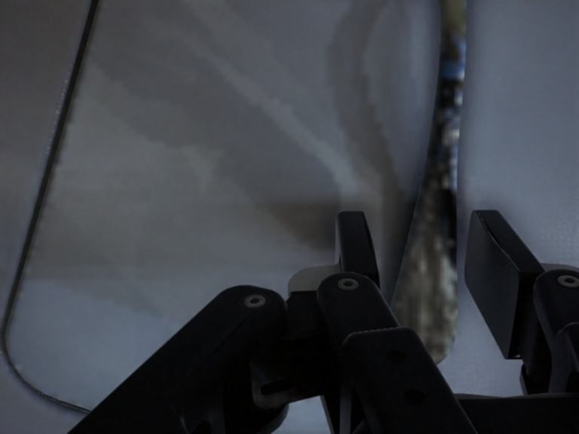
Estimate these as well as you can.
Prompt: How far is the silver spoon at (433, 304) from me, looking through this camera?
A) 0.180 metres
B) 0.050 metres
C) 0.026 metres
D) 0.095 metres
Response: A

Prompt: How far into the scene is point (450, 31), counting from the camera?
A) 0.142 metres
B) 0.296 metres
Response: A

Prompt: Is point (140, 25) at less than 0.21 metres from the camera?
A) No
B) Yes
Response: B

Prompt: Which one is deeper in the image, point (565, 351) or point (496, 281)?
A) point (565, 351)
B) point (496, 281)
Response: B

